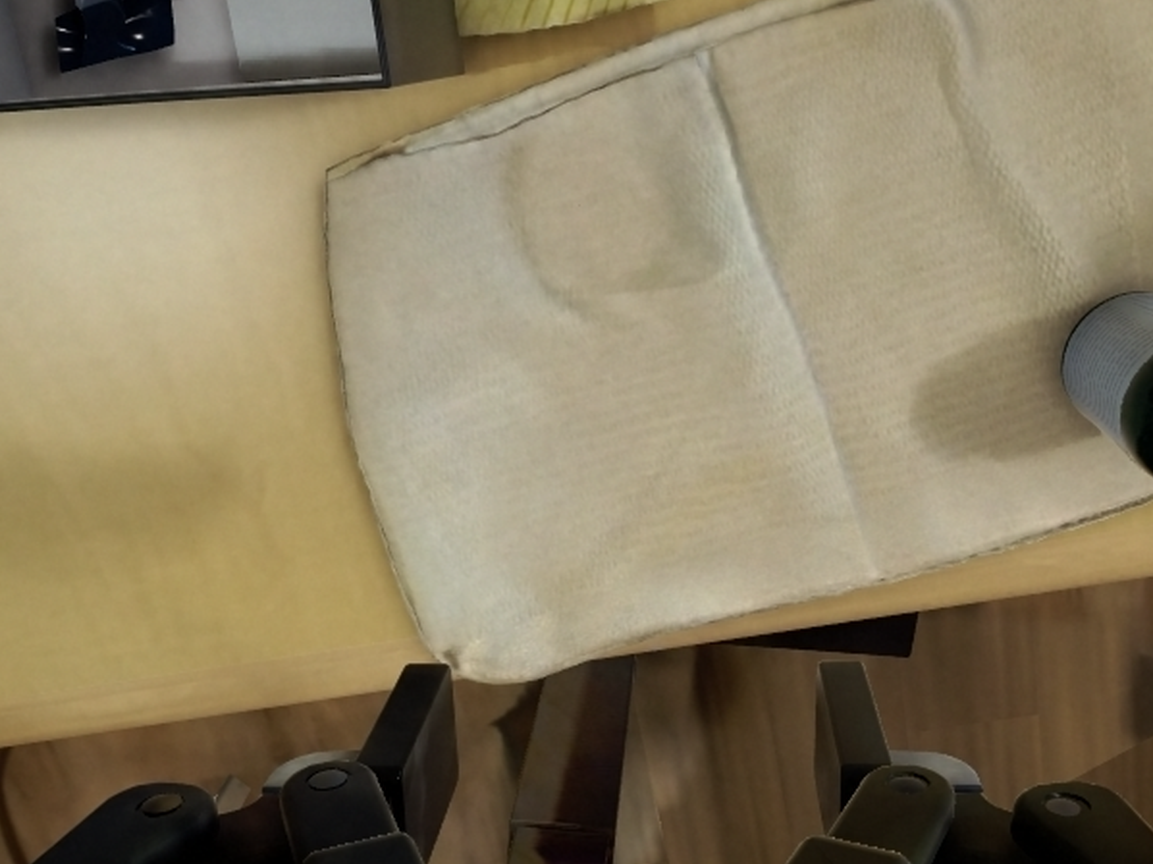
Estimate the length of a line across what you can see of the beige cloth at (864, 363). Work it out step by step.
Actual size ≈ 22.2 cm
Endpoints: (751, 0), (930, 572)
Size in pixels = √((930 − 751)² + (572 − 0)²) = 599 px
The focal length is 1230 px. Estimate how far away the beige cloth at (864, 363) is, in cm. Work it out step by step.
Depth = focal length × actual size / size in pixels = 1230 × 22.2 / 599 = 45.6 cm
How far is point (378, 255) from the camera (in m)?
0.441
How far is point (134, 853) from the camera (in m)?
0.139
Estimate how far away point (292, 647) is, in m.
0.516
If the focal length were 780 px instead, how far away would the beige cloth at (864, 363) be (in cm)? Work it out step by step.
Depth = focal length × actual size / size in pixels = 780 × 22.2 / 599 = 28.9 cm
